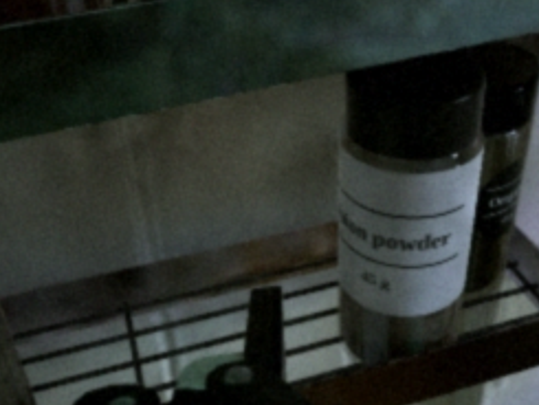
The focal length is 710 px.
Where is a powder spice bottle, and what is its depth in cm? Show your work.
Location: (388, 296)
Edges: (338, 206), (474, 211)
Size in the image = √((474 - 338)² + (211 - 206)²) = 136 px
True size ≈ 4.1 cm
Distance = focal length × true size / size in the image = 710 × 4.1 / 136 = 21.4 cm
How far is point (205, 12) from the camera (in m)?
0.153
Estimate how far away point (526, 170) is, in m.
0.284
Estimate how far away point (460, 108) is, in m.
0.189
